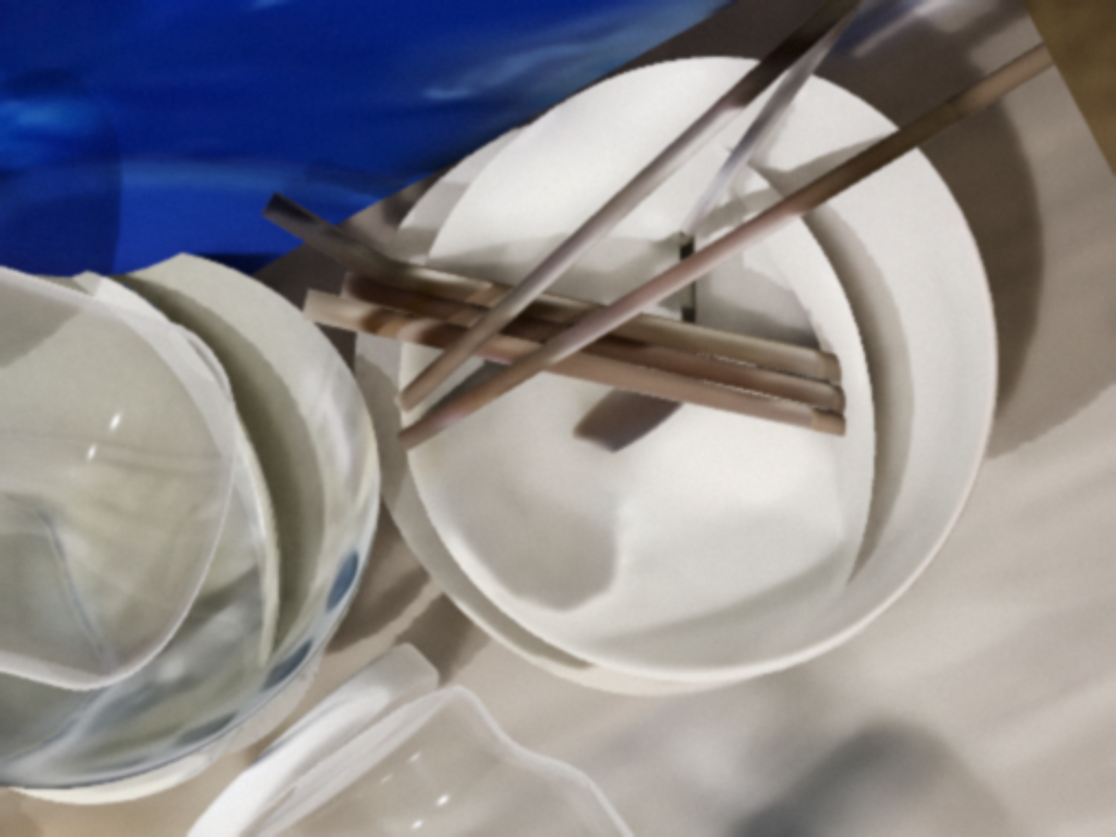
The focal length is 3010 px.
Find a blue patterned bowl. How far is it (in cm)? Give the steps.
Position in the image: (267, 522)
Opposite edges: (245, 427), (275, 642)
Size in pixels = √((275 - 245)² + (642 - 427)²) = 217 px
True size ≈ 6.6 cm
Distance = focal length · true size / size in pixels = 3010 · 6.6 / 217 = 91.5 cm
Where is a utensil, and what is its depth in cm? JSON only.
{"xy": [687, 236], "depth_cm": 87.7}
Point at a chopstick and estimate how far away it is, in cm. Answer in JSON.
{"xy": [687, 358], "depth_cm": 88.6}
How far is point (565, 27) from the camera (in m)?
0.875
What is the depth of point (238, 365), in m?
0.931
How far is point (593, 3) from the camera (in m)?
0.874
